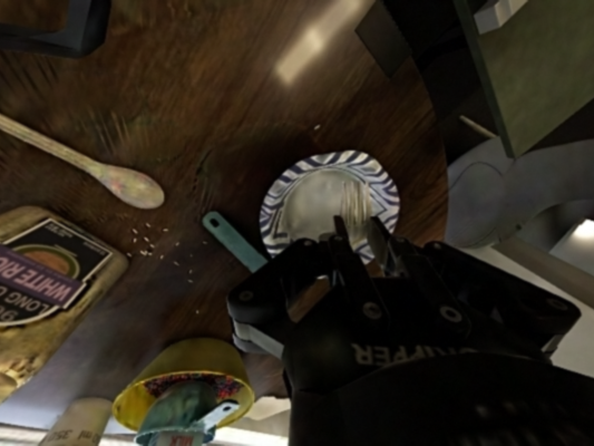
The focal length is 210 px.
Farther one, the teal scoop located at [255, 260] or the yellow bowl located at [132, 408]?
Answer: yellow bowl
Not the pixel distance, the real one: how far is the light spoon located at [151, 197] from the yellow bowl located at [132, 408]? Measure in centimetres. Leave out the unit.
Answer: 30.9
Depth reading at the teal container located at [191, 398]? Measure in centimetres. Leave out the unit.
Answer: 27.0
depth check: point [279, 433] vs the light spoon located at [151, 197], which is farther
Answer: point [279, 433]
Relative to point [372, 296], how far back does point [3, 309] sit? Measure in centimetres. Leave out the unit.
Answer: 7.7
